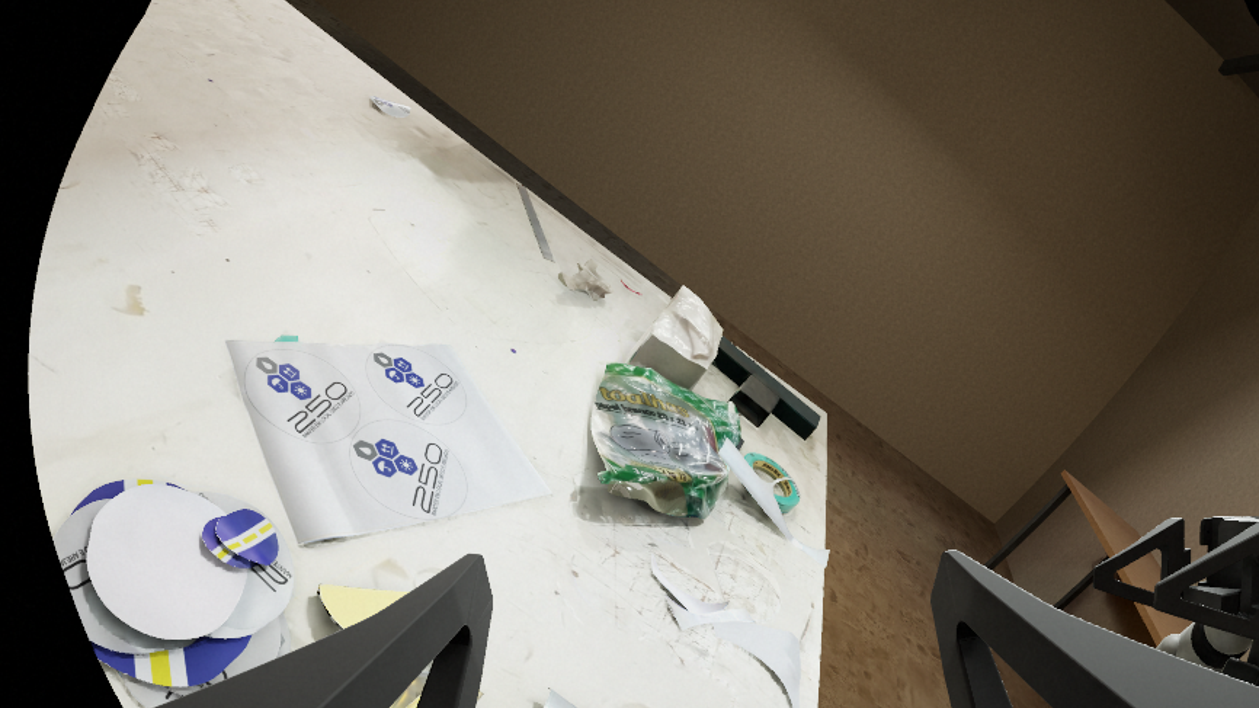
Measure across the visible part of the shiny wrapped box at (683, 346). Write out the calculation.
Physical span: about 10.9 cm
Edges: (653, 322), (707, 366)
Apparent span = sqrt((707 - 653)^2 + (366 - 322)^2) = 70 px
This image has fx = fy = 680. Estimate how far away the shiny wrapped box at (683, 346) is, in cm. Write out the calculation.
Depth = focal length * physical span / apparent span = 680 * 10.9 / 70 = 105.9 cm
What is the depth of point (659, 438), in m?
0.832
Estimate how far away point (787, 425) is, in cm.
121.6
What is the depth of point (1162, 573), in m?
0.359
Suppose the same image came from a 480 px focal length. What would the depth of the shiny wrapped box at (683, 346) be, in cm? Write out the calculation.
Depth = focal length * physical span / apparent span = 480 * 10.9 / 70 = 74.7 cm
